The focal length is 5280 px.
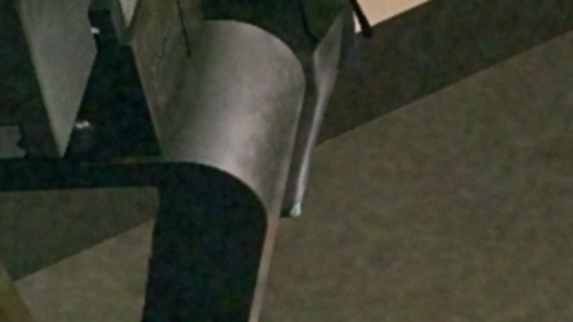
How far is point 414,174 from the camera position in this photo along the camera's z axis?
2.775 feet

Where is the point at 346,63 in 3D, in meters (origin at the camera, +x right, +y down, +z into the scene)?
(0.006, -0.011, 0.568)

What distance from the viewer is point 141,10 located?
457mm

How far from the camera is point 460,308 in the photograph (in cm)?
81.8

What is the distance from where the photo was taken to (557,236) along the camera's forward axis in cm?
83.0

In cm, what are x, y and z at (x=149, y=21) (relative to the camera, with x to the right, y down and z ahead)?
(-1.2, -1.2, 45.8)

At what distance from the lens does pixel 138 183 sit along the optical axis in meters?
0.463

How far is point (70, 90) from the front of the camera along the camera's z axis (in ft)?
1.446

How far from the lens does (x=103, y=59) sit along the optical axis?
455mm

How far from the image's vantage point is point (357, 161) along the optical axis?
2.788 feet

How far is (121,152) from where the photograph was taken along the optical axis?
1.513 feet

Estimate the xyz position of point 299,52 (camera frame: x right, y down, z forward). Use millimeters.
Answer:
(1, -12, 559)
